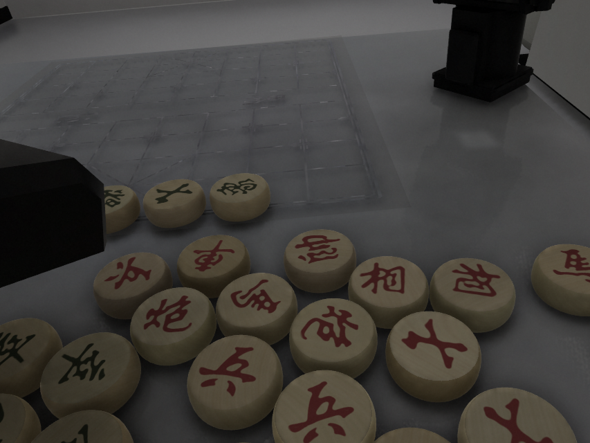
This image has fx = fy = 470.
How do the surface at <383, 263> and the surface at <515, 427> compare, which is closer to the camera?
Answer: Of the surface at <515, 427> and the surface at <383, 263>, the one nearer the lens is the surface at <515, 427>.
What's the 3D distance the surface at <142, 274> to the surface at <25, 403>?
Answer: Going straight from the surface at <142, 274> to the surface at <25, 403> covers 7.1 cm.
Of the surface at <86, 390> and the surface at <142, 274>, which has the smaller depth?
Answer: Looking at the surface at <86, 390> and the surface at <142, 274>, what sits nearer the lens is the surface at <86, 390>.
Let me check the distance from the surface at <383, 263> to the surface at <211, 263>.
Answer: The actual distance between the surface at <383, 263> and the surface at <211, 263> is close to 8.4 cm.
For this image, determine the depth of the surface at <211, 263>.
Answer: As far as I can tell, the surface at <211, 263> is 23.2 cm from the camera.
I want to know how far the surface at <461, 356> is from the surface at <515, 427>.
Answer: Taking depth into account, the surface at <461, 356> and the surface at <515, 427> are 3.0 cm apart.
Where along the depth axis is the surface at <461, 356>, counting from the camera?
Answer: As far as I can tell, the surface at <461, 356> is 17.3 cm from the camera.
